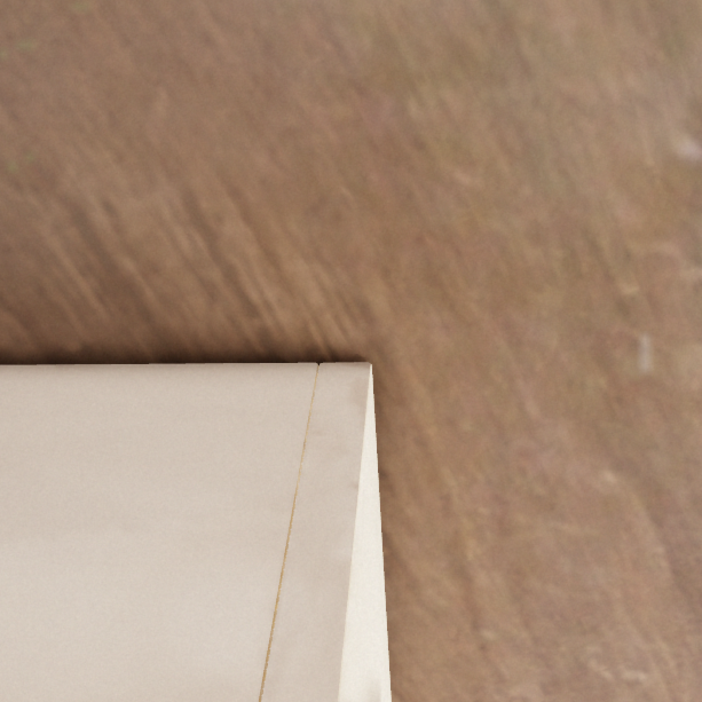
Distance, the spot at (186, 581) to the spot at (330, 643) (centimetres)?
Approximately 1.6 centimetres
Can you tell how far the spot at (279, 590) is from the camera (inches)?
Approximately 3.6 inches
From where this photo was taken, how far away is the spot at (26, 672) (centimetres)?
Approximately 8.4 centimetres
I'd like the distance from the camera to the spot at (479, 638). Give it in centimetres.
Approximately 15.0 centimetres
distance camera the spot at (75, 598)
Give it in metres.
Approximately 0.092 metres
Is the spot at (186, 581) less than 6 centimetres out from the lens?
No
